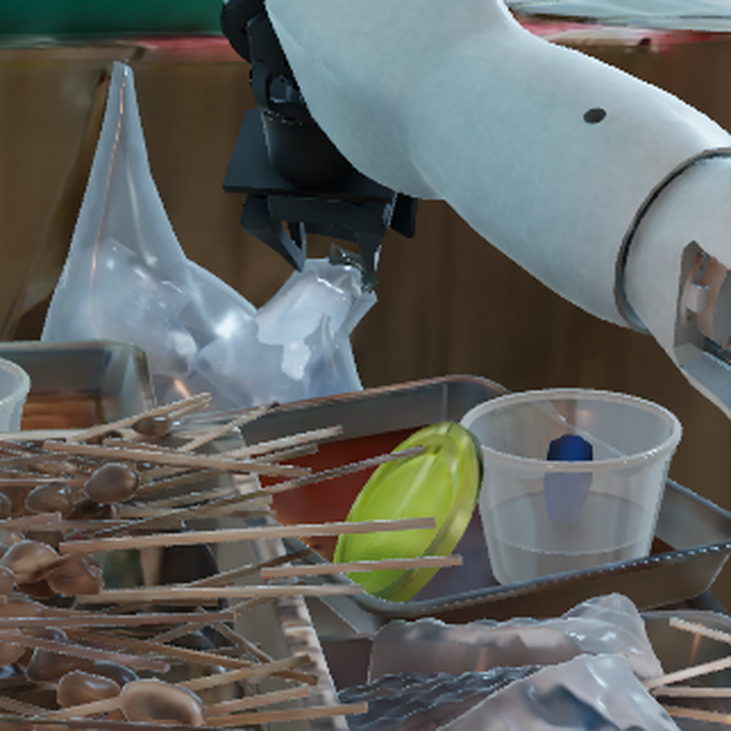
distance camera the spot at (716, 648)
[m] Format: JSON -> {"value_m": 1.148}
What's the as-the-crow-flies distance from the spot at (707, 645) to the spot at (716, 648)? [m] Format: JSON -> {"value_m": 0.006}
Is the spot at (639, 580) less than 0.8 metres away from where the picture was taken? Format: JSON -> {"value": false}
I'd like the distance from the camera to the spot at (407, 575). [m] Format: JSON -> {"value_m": 1.193}
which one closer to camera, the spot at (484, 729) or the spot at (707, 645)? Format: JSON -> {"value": "spot at (484, 729)"}
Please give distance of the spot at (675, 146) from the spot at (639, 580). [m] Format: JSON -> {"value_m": 0.397}
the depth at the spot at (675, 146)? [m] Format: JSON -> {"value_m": 0.908}
